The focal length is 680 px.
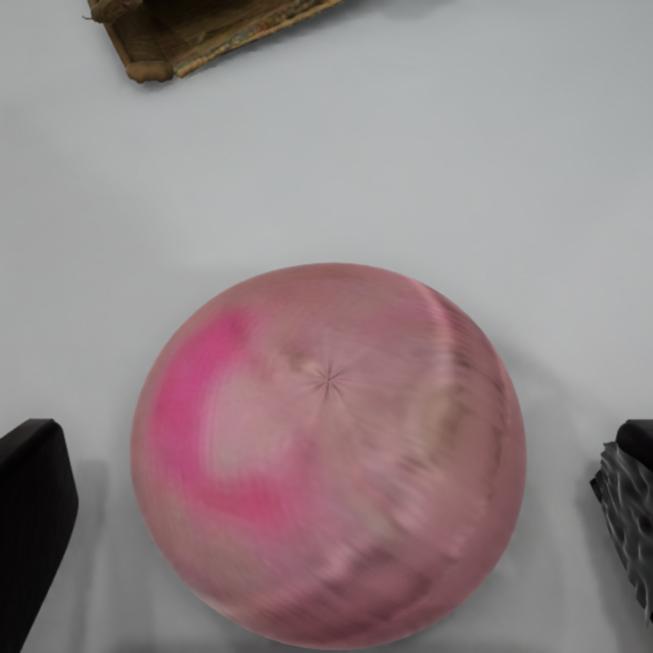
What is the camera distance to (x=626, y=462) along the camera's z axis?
11.6 cm

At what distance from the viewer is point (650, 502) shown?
0.11m

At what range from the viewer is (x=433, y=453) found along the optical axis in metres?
0.10

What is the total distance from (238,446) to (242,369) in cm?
1.2

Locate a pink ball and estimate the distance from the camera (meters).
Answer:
(327, 494), 0.093 meters

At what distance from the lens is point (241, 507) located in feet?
0.32

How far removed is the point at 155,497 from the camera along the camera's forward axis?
0.347 ft

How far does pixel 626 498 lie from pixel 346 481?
0.06 meters

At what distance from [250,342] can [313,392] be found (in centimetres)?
1.5

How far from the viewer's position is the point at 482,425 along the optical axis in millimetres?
100

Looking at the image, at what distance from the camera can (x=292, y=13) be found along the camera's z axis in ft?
0.64

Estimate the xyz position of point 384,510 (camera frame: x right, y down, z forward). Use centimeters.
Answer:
(0.8, 2.5, 9.3)

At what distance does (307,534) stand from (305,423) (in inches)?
0.60

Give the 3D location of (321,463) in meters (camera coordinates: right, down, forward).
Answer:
(-0.001, 0.019, 0.094)

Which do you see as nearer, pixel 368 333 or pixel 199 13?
pixel 368 333

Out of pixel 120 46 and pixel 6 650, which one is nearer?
pixel 6 650

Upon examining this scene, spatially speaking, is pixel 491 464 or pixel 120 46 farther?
pixel 120 46

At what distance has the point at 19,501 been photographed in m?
0.11
